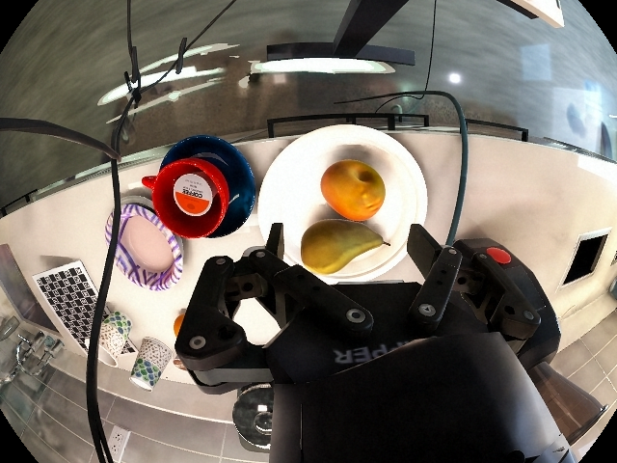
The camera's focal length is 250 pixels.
### depth from camera for the spot at pixel x=413, y=145
Use meters. No need to be exact. Just the number.
0.28

### Could you estimate how far the spot at pixel x=269, y=239 is from the camera? Use meters. No need to be exact. Just the number.
0.13

### Quick check: how far is the fruit at x=362, y=196 from the coffee pod at x=185, y=190? Use meters. No need to be exact. Just the number.
0.19

### For this image, determine the depth of the pear at x=339, y=239. Use meters. No need to be exact. Just the number.
0.28

### does the camera sit more than 0.1 m from the coffee pod at x=185, y=190
yes

